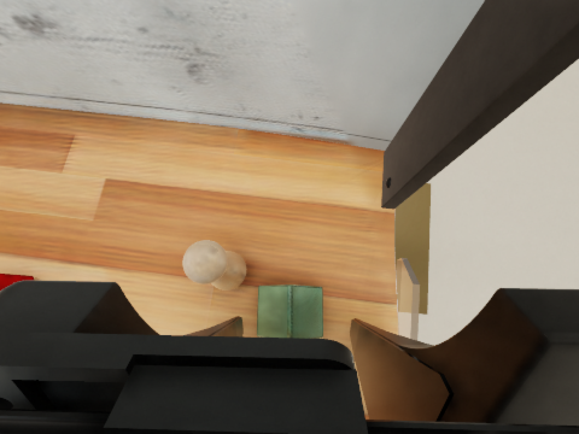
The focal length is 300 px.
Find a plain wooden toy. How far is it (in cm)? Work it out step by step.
Pixel: (212, 261)
Opposite edges: (209, 283), (220, 244)
Size in the image = √((220 - 209)² + (283 - 244)²) = 41 px
Real size ≈ 1.8 cm
Depth = focal length · real size / size in the image = 300 · 1.8 / 41 = 13.2 cm
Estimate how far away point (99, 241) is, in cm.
19.3
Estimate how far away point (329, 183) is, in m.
0.202
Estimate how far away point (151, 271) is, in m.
0.188
